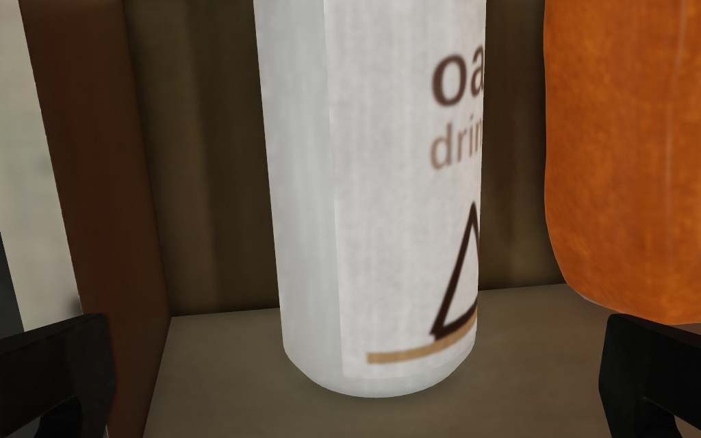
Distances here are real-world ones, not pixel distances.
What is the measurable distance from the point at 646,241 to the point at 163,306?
6.24 inches

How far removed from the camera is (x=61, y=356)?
0.10 m

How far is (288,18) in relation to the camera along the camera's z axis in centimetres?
18.4

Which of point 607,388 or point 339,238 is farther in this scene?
point 339,238

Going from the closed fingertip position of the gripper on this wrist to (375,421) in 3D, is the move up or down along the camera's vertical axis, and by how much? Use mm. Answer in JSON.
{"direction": "down", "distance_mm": 37}

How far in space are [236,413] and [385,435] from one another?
0.04 meters

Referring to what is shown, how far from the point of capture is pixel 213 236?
0.26m

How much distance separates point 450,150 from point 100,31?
0.324 ft

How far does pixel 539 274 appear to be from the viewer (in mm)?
283

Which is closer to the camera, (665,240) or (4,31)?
(4,31)

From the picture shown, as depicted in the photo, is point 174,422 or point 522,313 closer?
point 174,422

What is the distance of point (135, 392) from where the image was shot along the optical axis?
0.21 meters

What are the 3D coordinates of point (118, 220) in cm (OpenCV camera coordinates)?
(-6.3, 0.0, 20.2)

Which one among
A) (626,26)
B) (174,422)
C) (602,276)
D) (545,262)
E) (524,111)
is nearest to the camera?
(626,26)

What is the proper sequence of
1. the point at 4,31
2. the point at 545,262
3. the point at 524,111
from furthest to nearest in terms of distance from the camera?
the point at 545,262
the point at 524,111
the point at 4,31

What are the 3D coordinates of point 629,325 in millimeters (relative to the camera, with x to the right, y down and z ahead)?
(41, 16, 108)

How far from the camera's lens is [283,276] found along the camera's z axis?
223 mm

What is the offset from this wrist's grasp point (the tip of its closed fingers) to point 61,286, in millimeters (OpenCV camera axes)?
(-63, -6, 40)

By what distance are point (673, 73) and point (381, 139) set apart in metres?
0.08

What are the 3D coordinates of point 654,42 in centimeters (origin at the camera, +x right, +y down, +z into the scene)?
(7.7, -4.5, 18.9)

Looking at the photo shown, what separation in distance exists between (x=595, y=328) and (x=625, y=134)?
0.08 m

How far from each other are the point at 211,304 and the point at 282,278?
0.197ft

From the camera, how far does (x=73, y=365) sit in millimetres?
103

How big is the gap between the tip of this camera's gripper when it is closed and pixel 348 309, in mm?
89

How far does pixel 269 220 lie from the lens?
0.26 m

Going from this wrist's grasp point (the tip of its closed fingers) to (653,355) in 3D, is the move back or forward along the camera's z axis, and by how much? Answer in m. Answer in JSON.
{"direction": "back", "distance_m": 0.020}

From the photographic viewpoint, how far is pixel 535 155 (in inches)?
10.41
